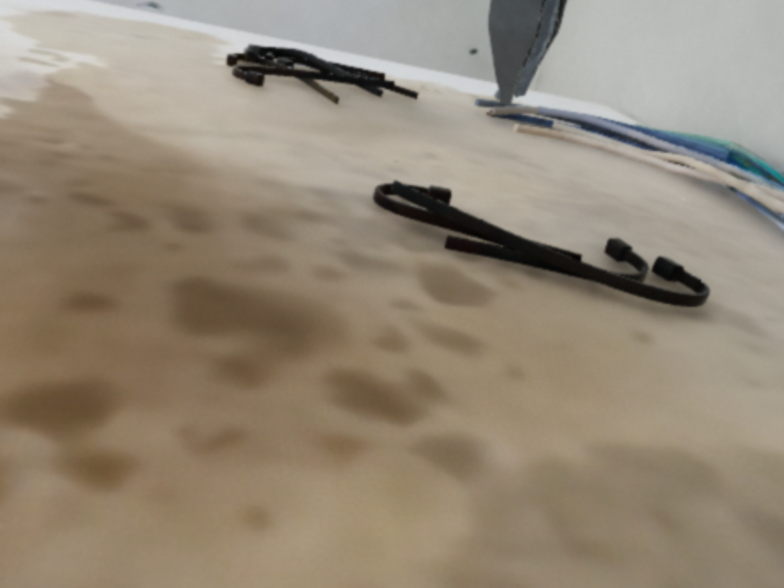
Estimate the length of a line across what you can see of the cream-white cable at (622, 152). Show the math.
Actual size ~ 14.8 cm
Endpoints: (514, 125), (712, 176)
Size in the image = sqrt((712 - 514)**2 + (176 - 125)**2) = 204 px
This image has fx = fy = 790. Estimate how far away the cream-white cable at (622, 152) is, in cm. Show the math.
Distance from the camera = focal length * actual size / size in the image = 790 * 14.8 / 204 = 57.3 cm
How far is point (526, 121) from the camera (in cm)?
63.7
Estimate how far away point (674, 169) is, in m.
0.576
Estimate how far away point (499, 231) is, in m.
0.308
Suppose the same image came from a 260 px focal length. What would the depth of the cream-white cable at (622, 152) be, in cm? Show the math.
Distance from the camera = focal length * actual size / size in the image = 260 * 14.8 / 204 = 18.9 cm
